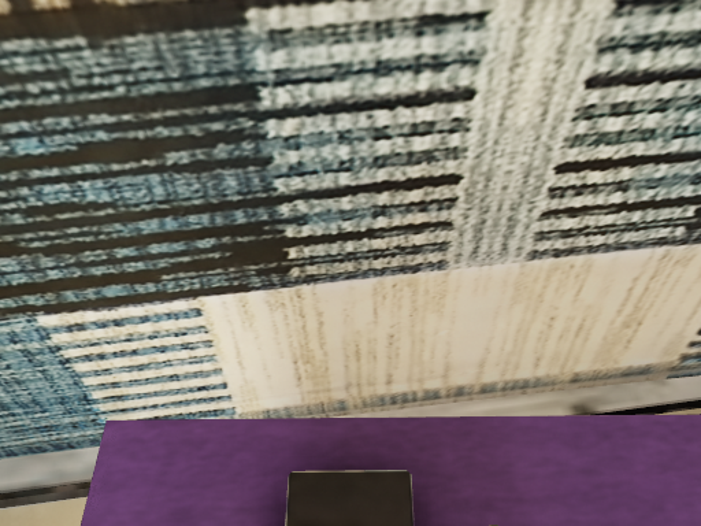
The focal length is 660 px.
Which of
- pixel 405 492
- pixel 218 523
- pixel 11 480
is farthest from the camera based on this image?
pixel 11 480

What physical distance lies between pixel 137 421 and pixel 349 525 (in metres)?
0.070

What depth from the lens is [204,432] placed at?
6.46 inches

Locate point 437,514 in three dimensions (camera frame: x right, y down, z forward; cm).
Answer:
(2.0, 5.7, 15.1)

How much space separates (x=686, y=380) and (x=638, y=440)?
270 millimetres

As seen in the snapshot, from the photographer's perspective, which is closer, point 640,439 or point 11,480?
point 640,439

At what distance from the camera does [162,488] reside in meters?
0.156

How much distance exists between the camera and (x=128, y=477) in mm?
158

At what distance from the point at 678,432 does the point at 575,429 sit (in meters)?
0.025

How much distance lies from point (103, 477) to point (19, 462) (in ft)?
0.854

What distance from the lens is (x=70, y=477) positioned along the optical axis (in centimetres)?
37.0

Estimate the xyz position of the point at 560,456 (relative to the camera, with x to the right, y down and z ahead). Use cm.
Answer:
(5.0, 4.6, 15.8)

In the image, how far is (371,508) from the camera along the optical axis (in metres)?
0.124

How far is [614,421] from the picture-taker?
16.4cm

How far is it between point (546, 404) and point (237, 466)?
27.2 centimetres

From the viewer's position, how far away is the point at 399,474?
0.420 ft

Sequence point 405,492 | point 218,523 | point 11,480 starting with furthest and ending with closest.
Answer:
point 11,480
point 218,523
point 405,492

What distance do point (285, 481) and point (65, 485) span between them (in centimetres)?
26.7

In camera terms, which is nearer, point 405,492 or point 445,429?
point 405,492

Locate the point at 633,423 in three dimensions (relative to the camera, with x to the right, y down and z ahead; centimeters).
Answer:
(6.9, 4.0, 16.3)

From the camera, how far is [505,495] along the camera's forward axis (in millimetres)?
153

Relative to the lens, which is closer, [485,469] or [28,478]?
[485,469]

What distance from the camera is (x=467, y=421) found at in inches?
6.47
